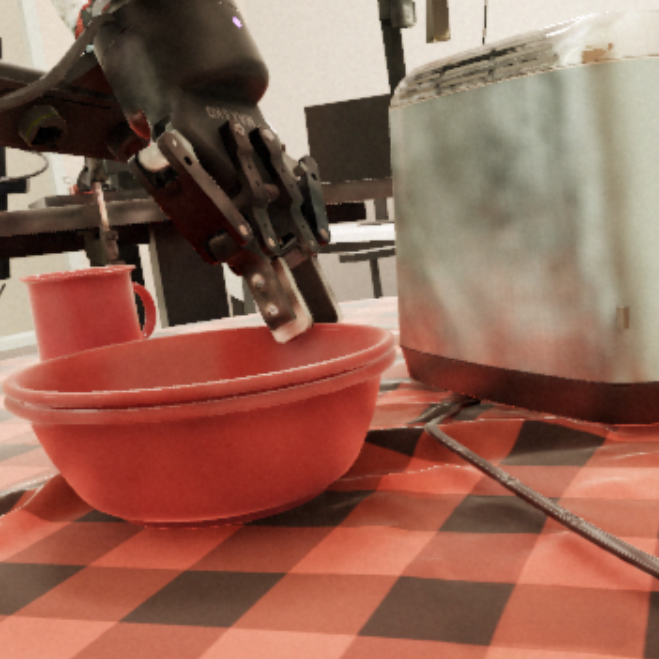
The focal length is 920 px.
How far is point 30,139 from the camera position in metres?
0.496

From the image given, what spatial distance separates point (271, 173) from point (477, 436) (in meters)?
0.173

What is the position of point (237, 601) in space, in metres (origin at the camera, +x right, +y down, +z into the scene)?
(-0.029, 0.087, 0.293)

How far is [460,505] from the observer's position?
1.161 feet

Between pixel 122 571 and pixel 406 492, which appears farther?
pixel 406 492

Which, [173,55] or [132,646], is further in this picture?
[173,55]

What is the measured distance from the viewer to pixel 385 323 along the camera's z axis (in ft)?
2.887

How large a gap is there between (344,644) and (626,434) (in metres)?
0.219

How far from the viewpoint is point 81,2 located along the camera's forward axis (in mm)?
471

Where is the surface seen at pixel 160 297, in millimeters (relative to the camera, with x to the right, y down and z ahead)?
(-205, -37, 1178)

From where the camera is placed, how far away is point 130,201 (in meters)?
1.068

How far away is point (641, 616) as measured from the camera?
9.64 inches

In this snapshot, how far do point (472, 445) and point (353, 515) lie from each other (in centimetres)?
8.4

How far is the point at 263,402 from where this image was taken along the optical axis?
326 millimetres

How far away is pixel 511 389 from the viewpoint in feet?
1.585

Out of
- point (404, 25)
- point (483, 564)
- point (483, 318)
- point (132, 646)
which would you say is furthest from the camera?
point (404, 25)

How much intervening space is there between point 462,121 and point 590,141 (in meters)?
0.087
